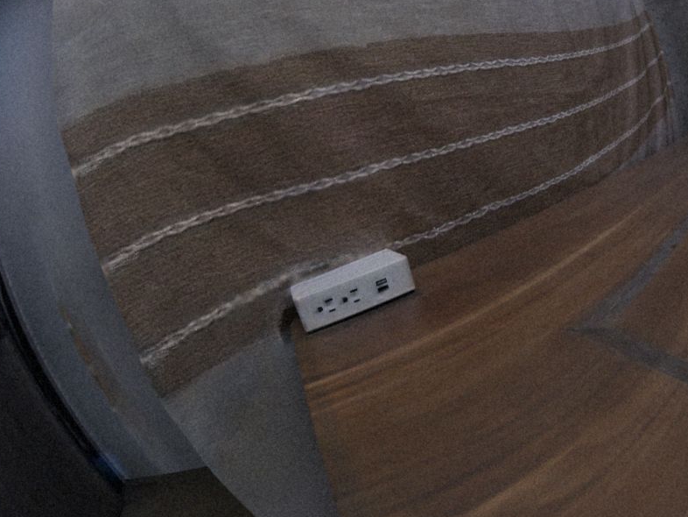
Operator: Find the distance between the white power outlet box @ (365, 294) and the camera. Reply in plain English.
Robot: About 37.6 centimetres.
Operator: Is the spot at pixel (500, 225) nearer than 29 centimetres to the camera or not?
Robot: no
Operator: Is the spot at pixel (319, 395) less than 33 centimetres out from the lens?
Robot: yes
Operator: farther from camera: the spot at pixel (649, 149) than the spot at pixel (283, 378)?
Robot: yes
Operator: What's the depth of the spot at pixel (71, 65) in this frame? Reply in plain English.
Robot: It's 24.7 centimetres away.
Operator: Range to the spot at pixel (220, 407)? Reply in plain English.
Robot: Looks like 36.7 centimetres.
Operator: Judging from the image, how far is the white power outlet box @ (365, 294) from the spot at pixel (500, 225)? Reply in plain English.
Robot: I'd say 26.9 centimetres.
